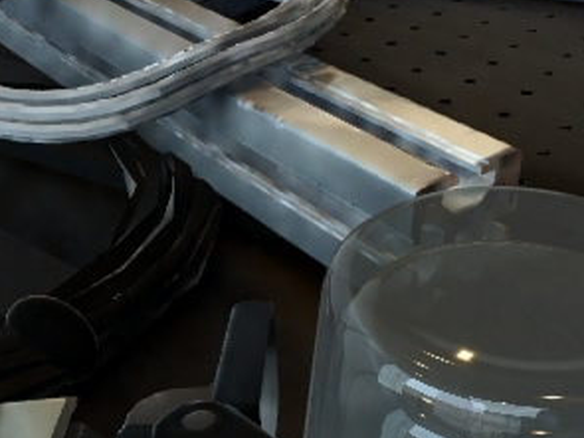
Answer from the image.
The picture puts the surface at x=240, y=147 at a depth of 298 mm.
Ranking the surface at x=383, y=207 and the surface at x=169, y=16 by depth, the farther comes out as the surface at x=169, y=16.
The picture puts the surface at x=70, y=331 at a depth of 225 mm.
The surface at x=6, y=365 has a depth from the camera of 220 mm.
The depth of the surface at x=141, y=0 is 354 mm.
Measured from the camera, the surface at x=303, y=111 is 258 mm away.
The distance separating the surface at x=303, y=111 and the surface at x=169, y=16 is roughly 103 mm.
